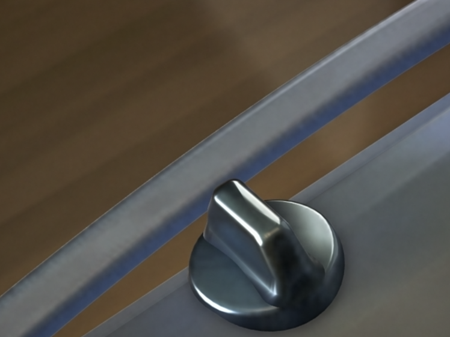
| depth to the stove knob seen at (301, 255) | 266 millimeters. |
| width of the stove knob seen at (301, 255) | 45 millimeters. |
